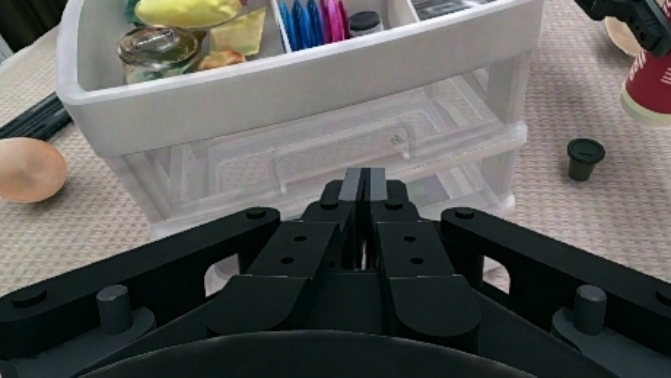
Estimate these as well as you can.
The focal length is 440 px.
distance camera to the long black folded laptop stand located at (45, 114): 0.57 m
distance from camera to the round trinket located at (167, 57): 0.21 m
measured depth of the point at (365, 0): 0.22 m
